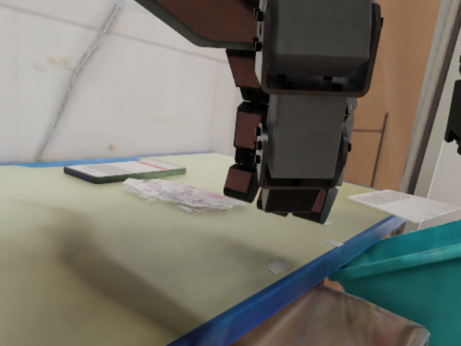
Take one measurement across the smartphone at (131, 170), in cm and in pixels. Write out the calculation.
True size ≈ 16.6 cm
Edges: (70, 175), (185, 167)
Size in pixels = √((185 - 70)² + (175 - 167)²) = 115 px
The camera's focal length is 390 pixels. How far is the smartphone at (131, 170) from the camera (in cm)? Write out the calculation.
Distance from the camera = focal length × true size / size in pixels = 390 × 16.6 / 115 = 56.3 cm
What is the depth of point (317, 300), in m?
0.360
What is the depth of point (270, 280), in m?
0.288
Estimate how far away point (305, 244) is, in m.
0.372
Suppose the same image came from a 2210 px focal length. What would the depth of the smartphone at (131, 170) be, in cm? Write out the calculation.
Distance from the camera = focal length × true size / size in pixels = 2210 × 16.6 / 115 = 319.0 cm
